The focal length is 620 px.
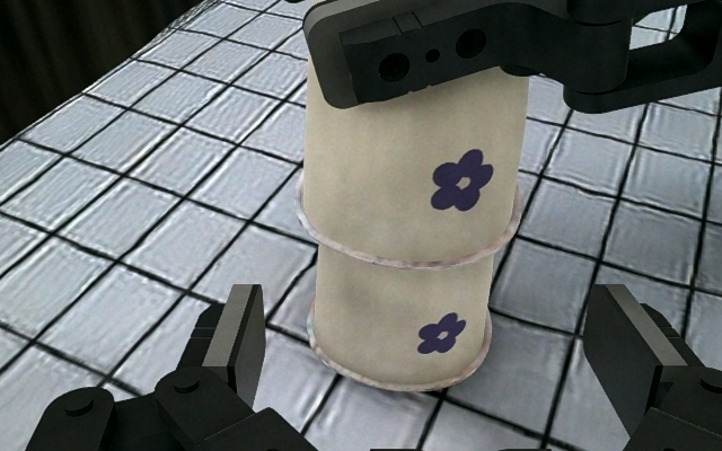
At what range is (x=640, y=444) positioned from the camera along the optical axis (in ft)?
0.32

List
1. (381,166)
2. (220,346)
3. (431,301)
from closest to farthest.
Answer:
1. (220,346)
2. (381,166)
3. (431,301)

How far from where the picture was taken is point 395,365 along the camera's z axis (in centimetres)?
21.5

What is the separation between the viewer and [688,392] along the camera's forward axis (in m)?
0.12

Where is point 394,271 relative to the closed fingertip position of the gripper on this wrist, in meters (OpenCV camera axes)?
(-0.007, -0.007, 0.018)

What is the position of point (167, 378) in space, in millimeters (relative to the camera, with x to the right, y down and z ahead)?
(-38, 30, 121)

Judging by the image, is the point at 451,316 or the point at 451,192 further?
the point at 451,316

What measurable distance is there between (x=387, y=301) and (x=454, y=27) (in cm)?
9.9

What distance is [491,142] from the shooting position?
0.520 ft

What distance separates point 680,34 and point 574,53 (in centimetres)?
2.6

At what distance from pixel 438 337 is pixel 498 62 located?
0.11 meters

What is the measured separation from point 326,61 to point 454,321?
109 mm

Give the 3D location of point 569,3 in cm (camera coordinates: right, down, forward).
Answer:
(3.7, -3.9, 10.9)

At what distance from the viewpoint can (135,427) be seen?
115 mm

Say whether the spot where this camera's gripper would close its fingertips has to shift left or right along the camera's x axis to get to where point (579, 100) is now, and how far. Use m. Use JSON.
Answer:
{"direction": "right", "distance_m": 0.025}

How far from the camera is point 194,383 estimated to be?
117 millimetres

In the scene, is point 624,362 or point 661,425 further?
point 624,362

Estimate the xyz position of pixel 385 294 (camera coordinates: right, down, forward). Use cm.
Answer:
(0.8, 2.2, 19.5)

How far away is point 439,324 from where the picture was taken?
20.3 centimetres

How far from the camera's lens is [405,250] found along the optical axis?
6.92 inches

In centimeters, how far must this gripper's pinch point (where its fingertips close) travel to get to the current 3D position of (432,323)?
3.4

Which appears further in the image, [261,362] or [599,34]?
[261,362]

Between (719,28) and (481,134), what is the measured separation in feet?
0.19

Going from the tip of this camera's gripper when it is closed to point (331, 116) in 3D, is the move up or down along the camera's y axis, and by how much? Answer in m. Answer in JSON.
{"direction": "up", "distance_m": 0.049}

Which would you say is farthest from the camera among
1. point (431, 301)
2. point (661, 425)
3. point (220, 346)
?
point (431, 301)

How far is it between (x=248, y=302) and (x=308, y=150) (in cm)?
5.1

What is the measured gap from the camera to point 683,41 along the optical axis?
0.12 meters
